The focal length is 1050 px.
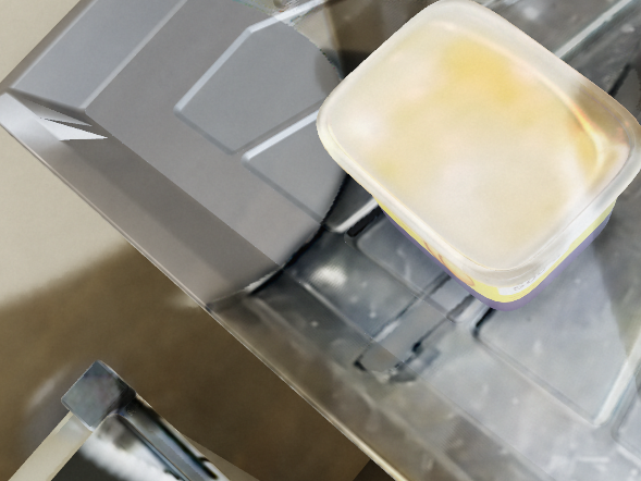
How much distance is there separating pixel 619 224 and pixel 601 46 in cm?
10.0

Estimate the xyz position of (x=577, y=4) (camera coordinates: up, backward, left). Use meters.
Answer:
(0.123, -0.543, -0.135)

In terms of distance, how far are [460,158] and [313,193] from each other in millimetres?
120

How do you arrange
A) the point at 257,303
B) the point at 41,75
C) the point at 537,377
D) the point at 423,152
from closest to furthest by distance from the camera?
the point at 423,152
the point at 537,377
the point at 257,303
the point at 41,75

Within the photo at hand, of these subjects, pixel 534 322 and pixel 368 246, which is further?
pixel 368 246

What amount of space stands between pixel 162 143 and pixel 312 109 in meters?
0.084

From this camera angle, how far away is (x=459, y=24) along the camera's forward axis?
1.515 ft

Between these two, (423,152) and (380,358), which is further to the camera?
(380,358)

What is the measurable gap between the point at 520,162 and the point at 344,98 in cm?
8.4

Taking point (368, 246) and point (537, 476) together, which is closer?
point (537, 476)

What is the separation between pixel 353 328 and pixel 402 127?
0.351 ft

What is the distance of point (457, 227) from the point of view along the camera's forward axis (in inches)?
16.68

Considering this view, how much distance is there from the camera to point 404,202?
0.433 metres

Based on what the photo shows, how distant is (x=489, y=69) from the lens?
1.474ft

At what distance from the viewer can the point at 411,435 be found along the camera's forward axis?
46.9cm

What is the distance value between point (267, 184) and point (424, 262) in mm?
95

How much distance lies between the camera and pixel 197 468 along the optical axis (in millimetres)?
634

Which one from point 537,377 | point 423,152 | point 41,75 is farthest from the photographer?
point 41,75

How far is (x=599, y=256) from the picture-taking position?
489 mm

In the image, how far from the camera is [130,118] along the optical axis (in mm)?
580

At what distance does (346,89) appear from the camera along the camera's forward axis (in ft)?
1.509

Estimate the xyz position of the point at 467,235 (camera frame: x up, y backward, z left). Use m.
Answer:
(0.002, -0.421, -0.059)

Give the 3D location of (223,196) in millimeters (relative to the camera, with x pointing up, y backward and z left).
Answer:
(23, -547, 50)
